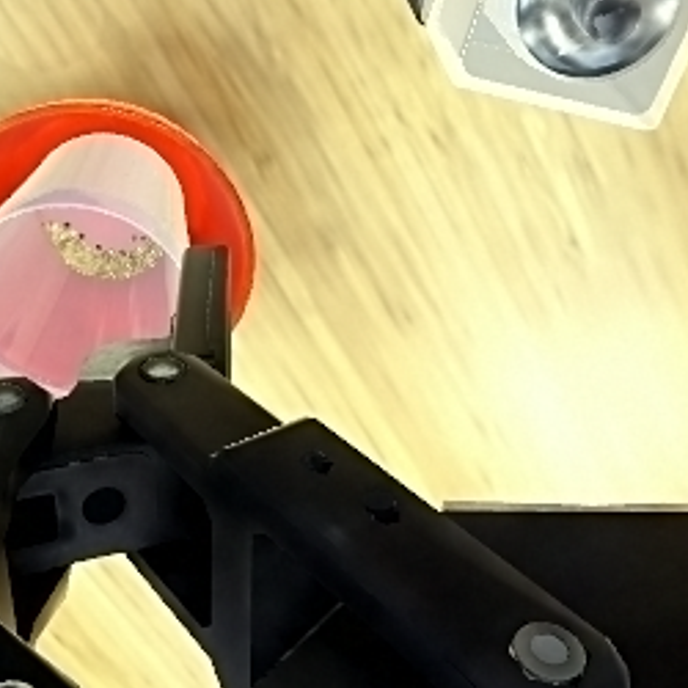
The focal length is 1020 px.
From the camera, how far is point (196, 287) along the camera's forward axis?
145 millimetres

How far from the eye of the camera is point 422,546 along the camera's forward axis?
0.09m

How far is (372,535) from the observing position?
9.0 cm

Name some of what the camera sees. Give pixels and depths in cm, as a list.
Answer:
- beige grains [144,257]: 37.8 cm

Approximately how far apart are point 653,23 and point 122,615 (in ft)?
1.29

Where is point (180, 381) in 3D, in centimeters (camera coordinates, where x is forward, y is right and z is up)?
(11.8, -1.9, -0.4)

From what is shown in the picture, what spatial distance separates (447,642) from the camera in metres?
0.08

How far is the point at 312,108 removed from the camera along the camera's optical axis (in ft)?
1.20

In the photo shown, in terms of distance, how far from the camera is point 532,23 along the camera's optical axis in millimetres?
203

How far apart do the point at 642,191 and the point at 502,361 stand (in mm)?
88

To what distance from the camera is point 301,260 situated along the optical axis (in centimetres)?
40.0

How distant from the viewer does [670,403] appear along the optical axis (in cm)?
45.1

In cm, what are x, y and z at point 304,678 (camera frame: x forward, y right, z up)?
(8.6, -0.4, -2.7)

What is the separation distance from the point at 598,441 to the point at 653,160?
130 millimetres

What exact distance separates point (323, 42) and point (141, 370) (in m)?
0.26
